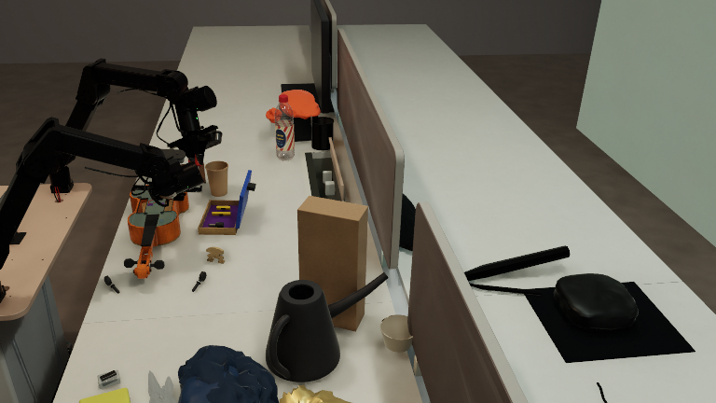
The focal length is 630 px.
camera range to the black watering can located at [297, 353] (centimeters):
125
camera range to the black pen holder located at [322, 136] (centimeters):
226
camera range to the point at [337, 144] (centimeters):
234
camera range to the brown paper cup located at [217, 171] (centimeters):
191
